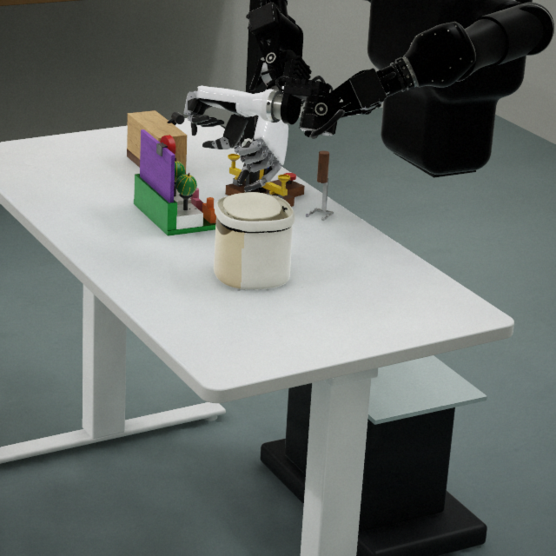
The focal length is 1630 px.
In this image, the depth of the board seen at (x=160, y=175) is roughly 3.01 m.
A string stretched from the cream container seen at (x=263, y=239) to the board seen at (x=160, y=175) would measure 0.34 m.
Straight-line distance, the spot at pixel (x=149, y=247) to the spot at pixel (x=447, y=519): 0.90 m.
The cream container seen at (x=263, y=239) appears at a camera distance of 2.75 m.
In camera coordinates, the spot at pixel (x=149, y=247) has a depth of 2.94 m.
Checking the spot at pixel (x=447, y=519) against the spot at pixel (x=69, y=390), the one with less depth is the spot at pixel (x=447, y=519).
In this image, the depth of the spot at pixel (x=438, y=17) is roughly 3.01 m.
